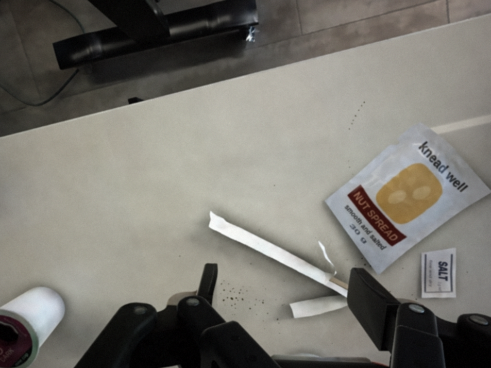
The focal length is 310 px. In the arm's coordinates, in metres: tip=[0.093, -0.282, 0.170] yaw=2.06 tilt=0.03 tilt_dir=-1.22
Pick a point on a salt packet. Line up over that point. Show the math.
Salt packet: pixel (441, 284)
Where the gripper would land: (267, 234)
Gap right in the picture ≈ 0.136 m
Gap up in the picture ≈ -0.034 m
Picture right, in the arm's axes = (cos(yaw), sin(yaw)) = (cos(2.06), sin(2.06)) = (-0.470, 0.883)
Picture up, in the arm's axes = (-sin(yaw), cos(yaw)) = (-0.883, -0.470)
Move = gap right × picture right + gap up × picture up = 0.136 × (-0.470, 0.883) + (-0.034) × (-0.883, -0.470) = (-0.034, 0.136) m
New position = tip + move = (0.093, -0.282) + (-0.034, 0.136) = (0.059, -0.146) m
Length of the move = √((-0.034)² + 0.136²) = 0.140 m
Already lined up (within 0.02 m)? 0.140 ≥ 0.02, so no
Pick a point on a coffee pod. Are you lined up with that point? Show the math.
Coffee pod: pixel (35, 310)
Where the gripper would land: (267, 234)
Gap right in the picture ≈ -0.170 m
Gap up in the picture ≈ -0.057 m
Picture right, in the arm's axes = (cos(yaw), sin(yaw)) = (cos(2.06), sin(2.06)) = (-0.470, 0.883)
Picture up, in the arm's axes = (-sin(yaw), cos(yaw)) = (-0.883, -0.470)
Move = gap right × picture right + gap up × picture up = -0.170 × (-0.470, 0.883) + (-0.057) × (-0.883, -0.470) = (0.130, -0.123) m
New position = tip + move = (0.093, -0.282) + (0.130, -0.123) = (0.223, -0.405) m
Length of the move = √(0.130² + (-0.123)²) = 0.179 m
Lined up (within 0.02 m)? 0.179 ≥ 0.02, so no
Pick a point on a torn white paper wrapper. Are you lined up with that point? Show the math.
Torn white paper wrapper: pixel (302, 305)
Where the gripper would land: (267, 234)
Gap right in the picture ≈ 0.029 m
Gap up in the picture ≈ -0.055 m
Picture right, in the arm's axes = (cos(yaw), sin(yaw)) = (cos(2.06), sin(2.06)) = (-0.470, 0.883)
Picture up, in the arm's axes = (-sin(yaw), cos(yaw)) = (-0.883, -0.470)
Move = gap right × picture right + gap up × picture up = 0.029 × (-0.470, 0.883) + (-0.055) × (-0.883, -0.470) = (0.035, 0.051) m
New position = tip + move = (0.093, -0.282) + (0.035, 0.051) = (0.128, -0.231) m
Length of the move = √(0.035² + 0.051²) = 0.062 m
Lined up (within 0.02 m)? 0.062 ≥ 0.02, so no
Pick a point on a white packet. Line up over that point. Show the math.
White packet: pixel (417, 195)
Where the gripper would land: (267, 234)
Gap right in the picture ≈ 0.103 m
Gap up in the picture ≈ 0.037 m
Picture right, in the arm's axes = (cos(yaw), sin(yaw)) = (cos(2.06), sin(2.06)) = (-0.470, 0.883)
Picture up, in the arm's axes = (-sin(yaw), cos(yaw)) = (-0.883, -0.470)
Move = gap right × picture right + gap up × picture up = 0.103 × (-0.470, 0.883) + 0.037 × (-0.883, -0.470) = (-0.081, 0.074) m
New position = tip + move = (0.093, -0.282) + (-0.081, 0.074) = (0.012, -0.208) m
Length of the move = √((-0.081)² + 0.074²) = 0.110 m
Already lined up (within 0.02 m)? 0.110 ≥ 0.02, so no
